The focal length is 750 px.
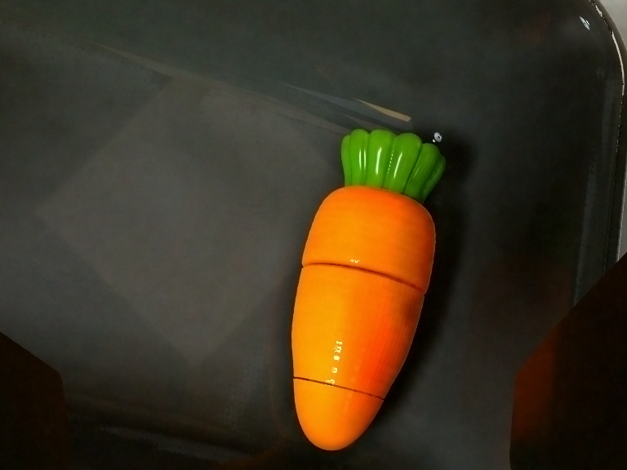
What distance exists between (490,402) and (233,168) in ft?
0.339

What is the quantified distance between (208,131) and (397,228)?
0.071 metres

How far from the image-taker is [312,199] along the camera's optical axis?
0.237m

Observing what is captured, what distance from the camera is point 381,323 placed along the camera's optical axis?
0.641ft

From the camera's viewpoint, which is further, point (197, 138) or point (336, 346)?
point (197, 138)

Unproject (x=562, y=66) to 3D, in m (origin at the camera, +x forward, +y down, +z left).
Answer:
(0.210, -0.048, -0.071)

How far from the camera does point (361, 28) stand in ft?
0.736

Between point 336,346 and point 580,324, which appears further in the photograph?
point 336,346

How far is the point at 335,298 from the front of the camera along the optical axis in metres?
0.196

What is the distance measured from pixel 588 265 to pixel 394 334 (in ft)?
0.172

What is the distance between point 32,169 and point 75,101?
2.4 centimetres

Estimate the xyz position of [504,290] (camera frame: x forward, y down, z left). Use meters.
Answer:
(0.205, 0.015, -0.053)

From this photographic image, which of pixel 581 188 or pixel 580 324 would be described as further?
pixel 581 188

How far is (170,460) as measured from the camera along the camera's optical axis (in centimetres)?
20.2

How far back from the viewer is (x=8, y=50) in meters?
0.224

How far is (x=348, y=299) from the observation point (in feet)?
0.641

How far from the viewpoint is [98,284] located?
0.702 ft

